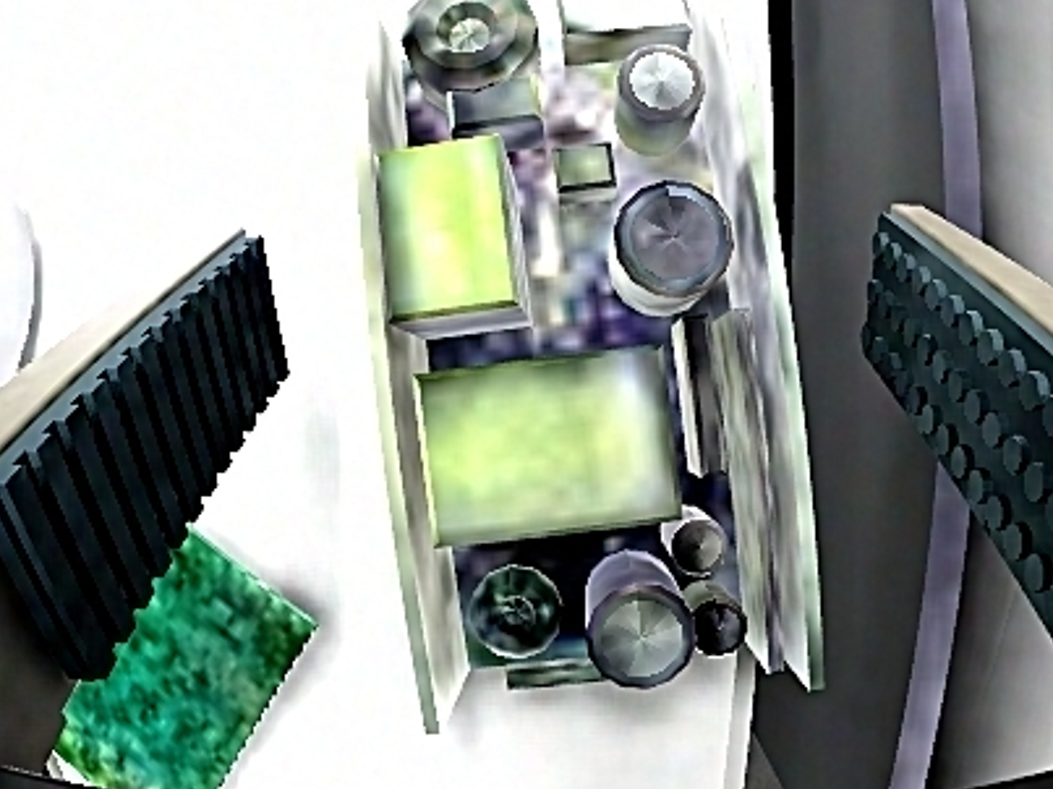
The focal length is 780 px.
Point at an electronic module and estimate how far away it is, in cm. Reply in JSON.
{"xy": [568, 225], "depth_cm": 11.4}
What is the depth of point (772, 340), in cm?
9.3
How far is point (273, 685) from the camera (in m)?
0.116
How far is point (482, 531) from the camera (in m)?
0.090
